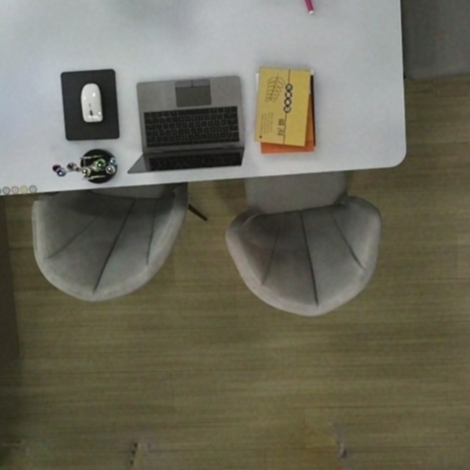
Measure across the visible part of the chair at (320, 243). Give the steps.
True size ≈ 43.4 cm
Opposite edges: (228, 250), (380, 239)
Size in pixels = √((380 − 228)² + (250 − 239)²) = 152 px
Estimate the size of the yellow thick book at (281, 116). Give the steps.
True size ≈ 20.1 cm
Opposite edges: (279, 143), (285, 69)
Size in pixels = √((285 − 279)² + (143 − 69)²) = 74 px
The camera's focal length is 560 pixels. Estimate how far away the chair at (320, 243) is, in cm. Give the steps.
Depth = focal length × true size ÷ size in pixels = 560 × 43.4 ÷ 152 = 159.9 cm
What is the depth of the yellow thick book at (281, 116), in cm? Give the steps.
Depth = focal length × true size ÷ size in pixels = 560 × 20.1 ÷ 74 = 152.1 cm
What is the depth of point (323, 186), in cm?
191.4
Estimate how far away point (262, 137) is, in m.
1.55
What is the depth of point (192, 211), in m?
2.23
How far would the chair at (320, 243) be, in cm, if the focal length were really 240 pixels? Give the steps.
Depth = focal length × true size ÷ size in pixels = 240 × 43.4 ÷ 152 = 68.5 cm
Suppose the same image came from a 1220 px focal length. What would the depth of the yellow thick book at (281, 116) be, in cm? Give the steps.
Depth = focal length × true size ÷ size in pixels = 1220 × 20.1 ÷ 74 = 331.4 cm
